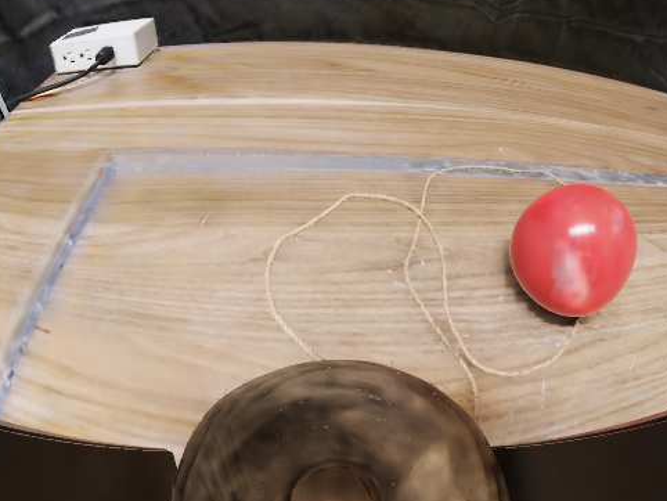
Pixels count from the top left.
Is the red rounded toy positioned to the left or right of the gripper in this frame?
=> Looks like right.
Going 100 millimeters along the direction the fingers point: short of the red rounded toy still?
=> No
